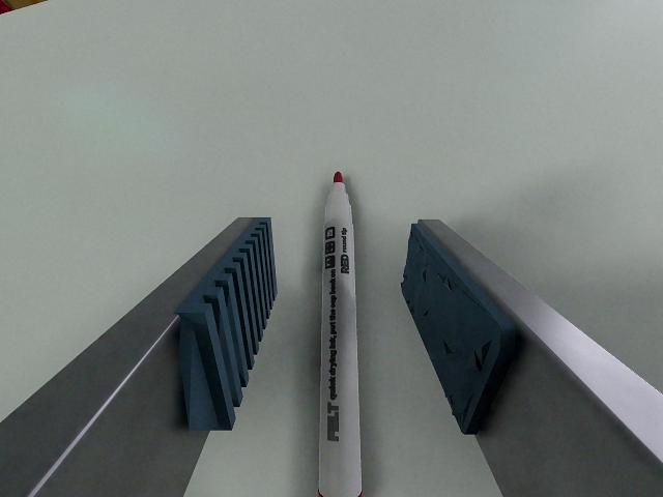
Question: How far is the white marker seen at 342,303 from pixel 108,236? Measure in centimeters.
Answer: ~10.5 cm.

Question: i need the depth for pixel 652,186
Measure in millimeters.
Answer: ~124 mm.

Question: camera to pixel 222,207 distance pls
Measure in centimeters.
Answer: ~11.9 cm.

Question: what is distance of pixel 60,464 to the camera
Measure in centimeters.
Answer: ~1.9 cm.

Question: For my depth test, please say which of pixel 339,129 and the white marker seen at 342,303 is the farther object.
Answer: Pixel 339,129.

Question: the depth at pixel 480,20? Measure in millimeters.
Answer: ~165 mm.

